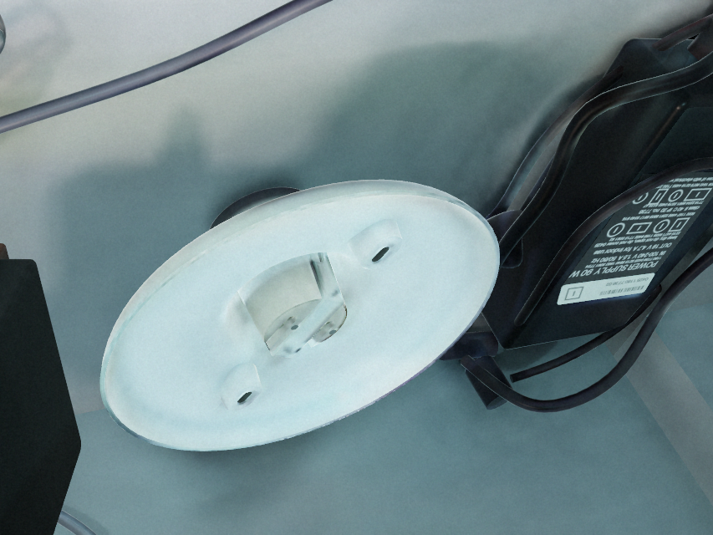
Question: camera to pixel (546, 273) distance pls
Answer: 35.9 cm

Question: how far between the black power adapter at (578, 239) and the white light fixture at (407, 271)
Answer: 7.7 cm

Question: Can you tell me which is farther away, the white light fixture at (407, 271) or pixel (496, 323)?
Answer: Pixel (496, 323)

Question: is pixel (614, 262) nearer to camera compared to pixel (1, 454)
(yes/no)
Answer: No

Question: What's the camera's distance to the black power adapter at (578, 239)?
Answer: 34.3 cm

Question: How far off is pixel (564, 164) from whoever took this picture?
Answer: 30.7 cm

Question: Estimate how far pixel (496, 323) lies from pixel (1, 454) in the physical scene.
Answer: 35.1 cm

